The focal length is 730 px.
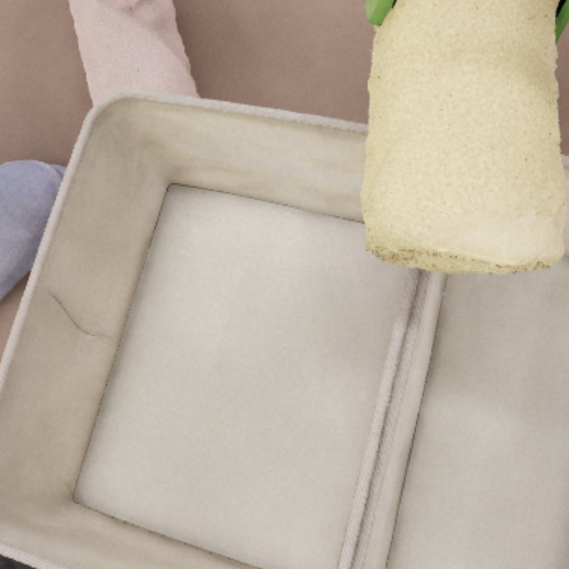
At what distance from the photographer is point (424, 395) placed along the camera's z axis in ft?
1.69

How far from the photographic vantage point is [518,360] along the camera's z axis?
0.51 metres

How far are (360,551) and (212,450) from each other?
179mm

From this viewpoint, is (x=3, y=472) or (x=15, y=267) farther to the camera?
(x=15, y=267)

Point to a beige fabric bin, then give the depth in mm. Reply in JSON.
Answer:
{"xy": [235, 450], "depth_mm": 523}

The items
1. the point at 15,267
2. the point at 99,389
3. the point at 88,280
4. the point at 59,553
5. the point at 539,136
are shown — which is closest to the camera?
the point at 539,136

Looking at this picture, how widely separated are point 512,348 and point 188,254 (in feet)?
0.80

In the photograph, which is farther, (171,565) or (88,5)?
(88,5)

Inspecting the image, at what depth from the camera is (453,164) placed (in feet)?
0.94

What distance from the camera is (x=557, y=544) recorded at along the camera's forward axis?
18.90 inches

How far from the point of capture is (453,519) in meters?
0.49

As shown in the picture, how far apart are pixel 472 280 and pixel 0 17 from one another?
0.50 m

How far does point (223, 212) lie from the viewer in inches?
22.39

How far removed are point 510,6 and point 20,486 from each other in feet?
1.31

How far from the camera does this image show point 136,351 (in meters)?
0.55

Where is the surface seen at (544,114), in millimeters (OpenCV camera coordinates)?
(102, -67, 296)

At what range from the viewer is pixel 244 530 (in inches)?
20.05

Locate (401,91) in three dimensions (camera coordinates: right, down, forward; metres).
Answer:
(0.048, -0.080, 0.303)
